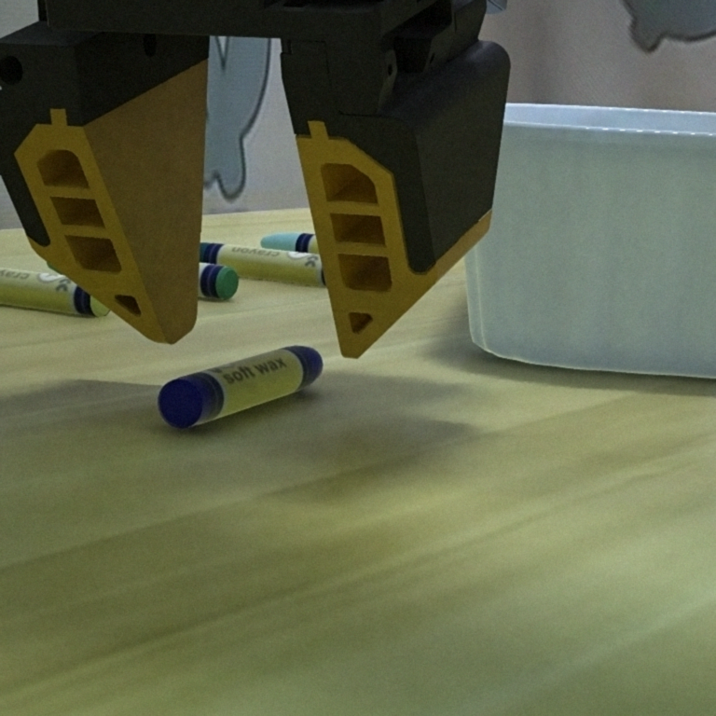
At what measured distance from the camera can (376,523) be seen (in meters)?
0.35

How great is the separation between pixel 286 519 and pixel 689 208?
8.03 inches

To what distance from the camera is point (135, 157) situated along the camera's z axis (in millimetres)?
455

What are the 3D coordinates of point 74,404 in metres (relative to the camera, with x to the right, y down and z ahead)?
(-0.061, 0.010, 0.454)

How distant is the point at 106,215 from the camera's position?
45.0 centimetres

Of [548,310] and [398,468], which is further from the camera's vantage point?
[548,310]

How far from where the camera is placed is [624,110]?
751mm

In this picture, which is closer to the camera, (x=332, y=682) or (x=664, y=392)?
(x=332, y=682)

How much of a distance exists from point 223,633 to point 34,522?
2.71 inches

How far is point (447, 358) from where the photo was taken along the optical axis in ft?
1.80

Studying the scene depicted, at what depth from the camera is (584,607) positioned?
306 millimetres

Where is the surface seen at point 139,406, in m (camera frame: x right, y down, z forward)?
(-0.047, 0.010, 0.454)

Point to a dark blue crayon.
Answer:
(238,391)

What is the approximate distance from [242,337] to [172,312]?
9.6cm

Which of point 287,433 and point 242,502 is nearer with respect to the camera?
point 242,502

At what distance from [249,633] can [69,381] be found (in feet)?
0.68

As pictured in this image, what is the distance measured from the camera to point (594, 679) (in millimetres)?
271

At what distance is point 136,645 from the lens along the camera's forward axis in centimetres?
27.6
